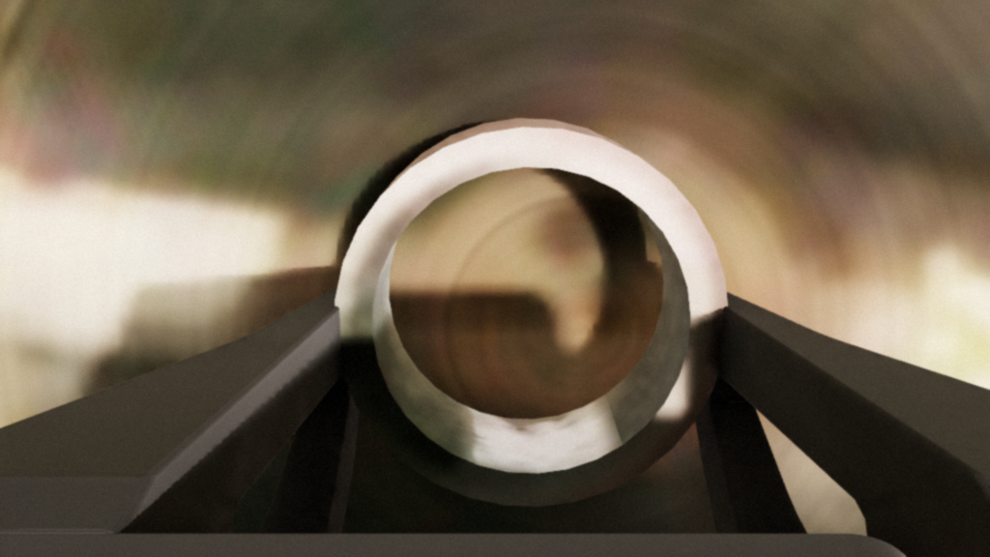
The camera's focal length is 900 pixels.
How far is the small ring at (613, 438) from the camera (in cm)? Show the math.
Real size ≈ 5.2 cm
Edges: (420, 474), (643, 159)
Apparent size = √((643 - 420)² + (474 - 159)²) = 386 px
Distance = focal length · real size / apparent size = 900 · 5.2 / 386 = 12.1 cm
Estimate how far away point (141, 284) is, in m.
0.15
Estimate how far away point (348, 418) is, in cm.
12.6
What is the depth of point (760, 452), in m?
0.12
